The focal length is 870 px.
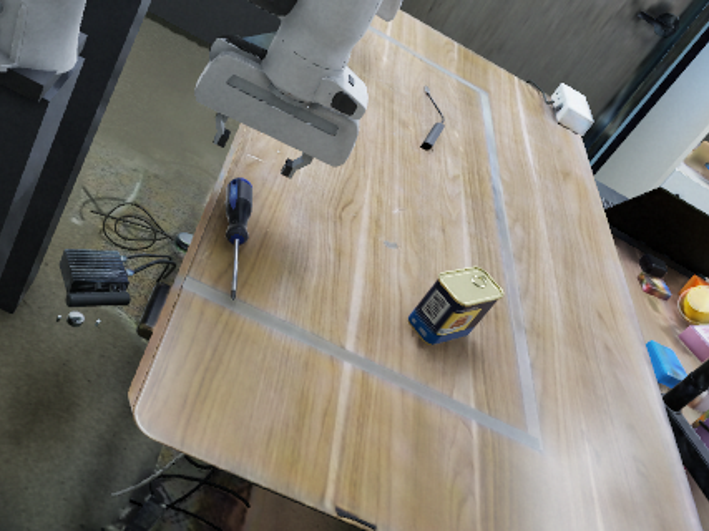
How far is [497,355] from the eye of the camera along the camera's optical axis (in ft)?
3.853

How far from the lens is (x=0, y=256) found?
4.318 feet

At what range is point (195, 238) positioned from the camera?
103.4cm

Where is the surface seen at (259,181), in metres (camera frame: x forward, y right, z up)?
(1.192, -0.129, 0.115)

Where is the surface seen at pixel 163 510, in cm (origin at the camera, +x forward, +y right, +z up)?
(175.3, -38.5, -49.4)

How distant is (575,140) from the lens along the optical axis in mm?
1993

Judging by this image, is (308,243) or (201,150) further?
(201,150)

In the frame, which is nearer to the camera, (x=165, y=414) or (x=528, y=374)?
(x=165, y=414)

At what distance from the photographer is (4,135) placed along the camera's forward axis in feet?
3.662

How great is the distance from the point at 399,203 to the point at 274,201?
249 mm

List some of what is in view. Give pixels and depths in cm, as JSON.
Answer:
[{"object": "yellow container", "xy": [701, 309], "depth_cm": 186.7}, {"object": "screwdriver", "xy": [239, 211], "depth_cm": 106.5}, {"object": "white power box", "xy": [568, 100], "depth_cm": 201.9}]

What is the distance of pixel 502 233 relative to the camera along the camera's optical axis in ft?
4.771

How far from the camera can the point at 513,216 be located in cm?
152.5

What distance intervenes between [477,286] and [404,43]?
0.926 metres

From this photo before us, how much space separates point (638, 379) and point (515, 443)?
361 mm

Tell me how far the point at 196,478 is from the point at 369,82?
3.002 feet

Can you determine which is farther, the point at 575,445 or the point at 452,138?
the point at 452,138

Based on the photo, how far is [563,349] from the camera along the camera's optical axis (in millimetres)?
1277
